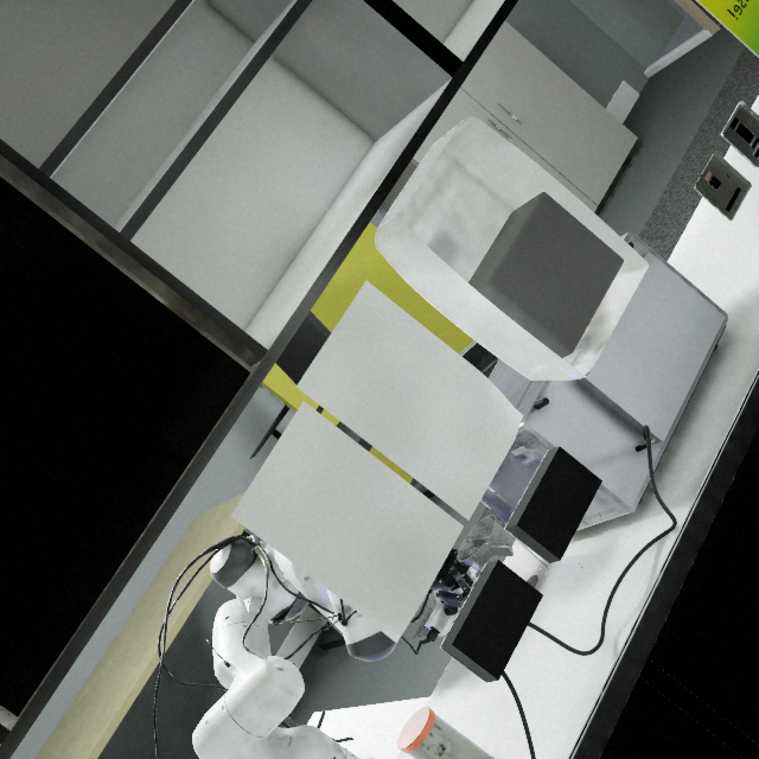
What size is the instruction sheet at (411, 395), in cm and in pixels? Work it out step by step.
Actual size: about 31.4 cm
Endpoints: (331, 333), (500, 464)
Size in pixels = sqrt((500 - 331)^2 + (464 - 333)^2) = 214 px
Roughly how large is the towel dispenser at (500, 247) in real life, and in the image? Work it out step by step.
Actual size: about 39.8 cm
Endpoints: (411, 176), (610, 335)
Size in pixels = sqrt((610 - 411)^2 + (335 - 176)^2) = 255 px
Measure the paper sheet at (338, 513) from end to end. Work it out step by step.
Actual size: about 29.1 cm
Endpoints: (267, 458), (431, 584)
Size in pixels = sqrt((431 - 267)^2 + (584 - 458)^2) = 207 px
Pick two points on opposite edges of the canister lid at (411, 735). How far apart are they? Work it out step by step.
Actual size: about 7.5 cm
Endpoints: (402, 750), (430, 708)
Size in pixels = sqrt((430 - 402)^2 + (750 - 708)^2) = 50 px
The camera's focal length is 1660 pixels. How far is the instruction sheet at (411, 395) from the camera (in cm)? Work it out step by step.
Distance from the camera = focal length * actual size / size in pixels = 1660 * 31.4 / 214 = 243.6 cm
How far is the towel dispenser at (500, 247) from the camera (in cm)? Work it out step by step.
Distance from the camera = focal length * actual size / size in pixels = 1660 * 39.8 / 255 = 259.1 cm
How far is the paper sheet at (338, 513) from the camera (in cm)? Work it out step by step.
Distance from the camera = focal length * actual size / size in pixels = 1660 * 29.1 / 207 = 233.4 cm
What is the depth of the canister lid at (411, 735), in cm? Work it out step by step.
Distance from the camera = focal length * actual size / size in pixels = 1660 * 7.5 / 50 = 249.0 cm
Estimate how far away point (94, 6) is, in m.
2.595
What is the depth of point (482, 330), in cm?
253.5
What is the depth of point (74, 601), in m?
2.081
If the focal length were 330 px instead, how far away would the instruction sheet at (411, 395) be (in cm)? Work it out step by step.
Distance from the camera = focal length * actual size / size in pixels = 330 * 31.4 / 214 = 48.4 cm
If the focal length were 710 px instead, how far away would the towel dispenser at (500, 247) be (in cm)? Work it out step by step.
Distance from the camera = focal length * actual size / size in pixels = 710 * 39.8 / 255 = 110.8 cm
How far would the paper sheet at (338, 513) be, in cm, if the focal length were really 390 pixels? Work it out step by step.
Distance from the camera = focal length * actual size / size in pixels = 390 * 29.1 / 207 = 54.8 cm
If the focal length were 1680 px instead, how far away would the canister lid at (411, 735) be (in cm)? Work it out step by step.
Distance from the camera = focal length * actual size / size in pixels = 1680 * 7.5 / 50 = 252.0 cm
